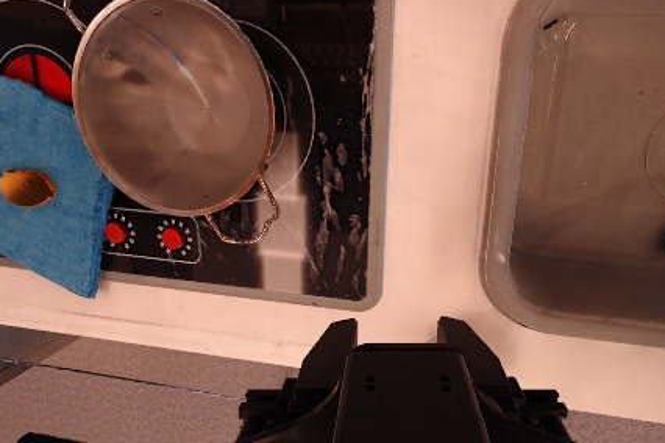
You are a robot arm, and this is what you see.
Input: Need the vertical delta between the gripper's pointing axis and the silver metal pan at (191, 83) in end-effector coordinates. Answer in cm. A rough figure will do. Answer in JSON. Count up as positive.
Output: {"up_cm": 11}
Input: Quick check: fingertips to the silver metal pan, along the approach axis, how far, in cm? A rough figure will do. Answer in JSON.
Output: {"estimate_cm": 7}
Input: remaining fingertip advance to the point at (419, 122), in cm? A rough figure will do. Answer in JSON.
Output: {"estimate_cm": 5}
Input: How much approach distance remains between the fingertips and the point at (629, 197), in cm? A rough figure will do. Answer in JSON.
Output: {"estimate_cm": 9}
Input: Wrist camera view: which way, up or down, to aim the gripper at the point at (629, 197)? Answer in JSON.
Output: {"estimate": "up"}
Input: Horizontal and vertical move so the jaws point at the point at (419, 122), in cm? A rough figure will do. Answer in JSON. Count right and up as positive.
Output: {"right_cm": 1, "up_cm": 9}
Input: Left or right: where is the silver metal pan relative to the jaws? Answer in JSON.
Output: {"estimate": "left"}
